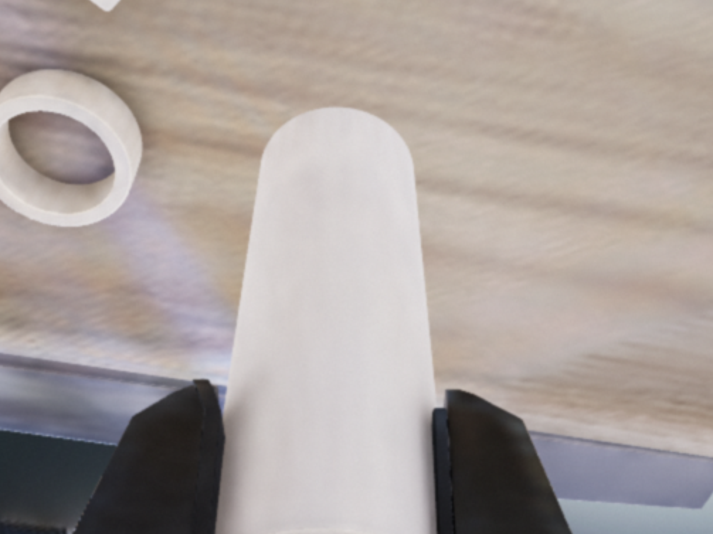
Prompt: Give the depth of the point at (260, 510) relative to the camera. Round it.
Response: Estimated at 4 in.

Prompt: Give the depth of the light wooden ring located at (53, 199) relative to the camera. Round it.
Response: Estimated at 10 in.

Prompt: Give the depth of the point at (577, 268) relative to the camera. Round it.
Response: Estimated at 11 in.

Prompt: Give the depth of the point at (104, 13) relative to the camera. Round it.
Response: Estimated at 9 in.

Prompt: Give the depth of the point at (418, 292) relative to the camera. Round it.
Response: Estimated at 5 in.

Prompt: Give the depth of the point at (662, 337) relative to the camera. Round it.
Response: Estimated at 12 in.

